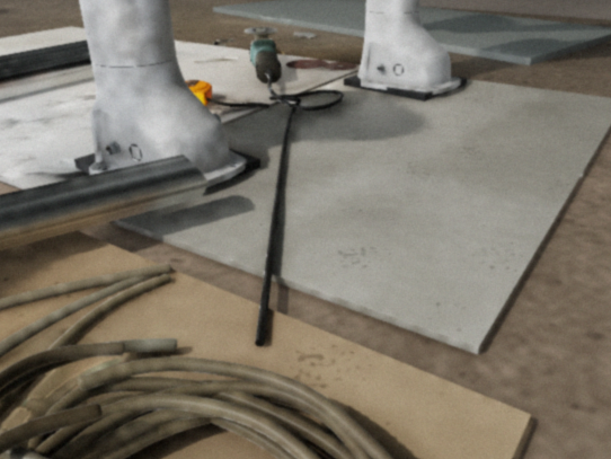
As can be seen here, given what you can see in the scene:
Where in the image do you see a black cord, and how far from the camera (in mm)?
(272, 238), 619 mm

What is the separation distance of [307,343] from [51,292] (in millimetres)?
245

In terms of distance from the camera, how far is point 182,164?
64.8cm

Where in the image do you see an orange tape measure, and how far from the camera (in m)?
(197, 89), 1.101 m

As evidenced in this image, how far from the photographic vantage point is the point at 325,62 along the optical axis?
141.9 cm

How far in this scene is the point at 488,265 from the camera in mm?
581

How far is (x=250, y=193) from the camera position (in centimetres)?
75.1

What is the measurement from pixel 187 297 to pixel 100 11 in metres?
0.40

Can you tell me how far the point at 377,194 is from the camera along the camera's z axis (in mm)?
740

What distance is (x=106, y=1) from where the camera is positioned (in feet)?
2.31

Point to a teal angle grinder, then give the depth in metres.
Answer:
[259, 59], 1.245 metres

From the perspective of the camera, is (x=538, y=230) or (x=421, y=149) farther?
(x=421, y=149)

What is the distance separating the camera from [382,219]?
677 mm

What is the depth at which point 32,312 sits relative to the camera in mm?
517

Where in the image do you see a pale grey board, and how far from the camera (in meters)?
(372, 239), 0.634 meters

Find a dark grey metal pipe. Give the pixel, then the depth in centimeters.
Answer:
(37,222), 57.4 centimeters

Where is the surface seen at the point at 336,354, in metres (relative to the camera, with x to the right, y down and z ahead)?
(0.025, 0.101, 0.462)

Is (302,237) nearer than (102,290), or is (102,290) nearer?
(102,290)

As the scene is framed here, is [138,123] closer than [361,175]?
Yes

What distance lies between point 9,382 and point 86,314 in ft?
0.42

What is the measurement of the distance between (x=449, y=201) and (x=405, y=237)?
115 millimetres

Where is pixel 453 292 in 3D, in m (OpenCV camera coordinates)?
(0.141, 0.060, 0.540)
